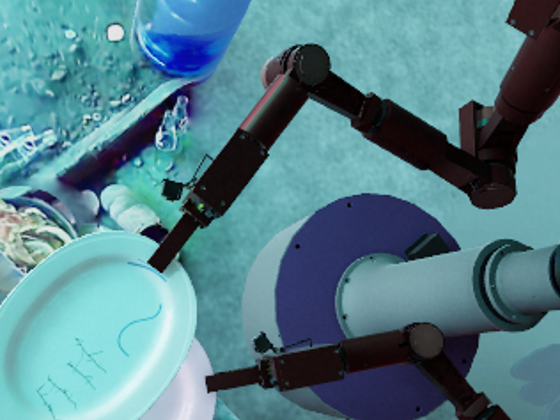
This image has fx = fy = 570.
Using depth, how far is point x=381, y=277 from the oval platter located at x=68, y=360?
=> About 0.802 meters.
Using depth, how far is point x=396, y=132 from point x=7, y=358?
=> About 0.554 meters.
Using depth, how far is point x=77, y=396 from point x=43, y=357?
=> About 0.057 meters.
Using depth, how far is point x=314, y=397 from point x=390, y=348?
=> About 0.569 meters.
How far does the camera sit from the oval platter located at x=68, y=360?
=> About 0.605 meters.
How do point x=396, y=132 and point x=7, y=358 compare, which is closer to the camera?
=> Point x=7, y=358.
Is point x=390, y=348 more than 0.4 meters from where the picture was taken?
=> Yes.
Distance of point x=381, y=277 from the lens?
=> About 1.263 meters.
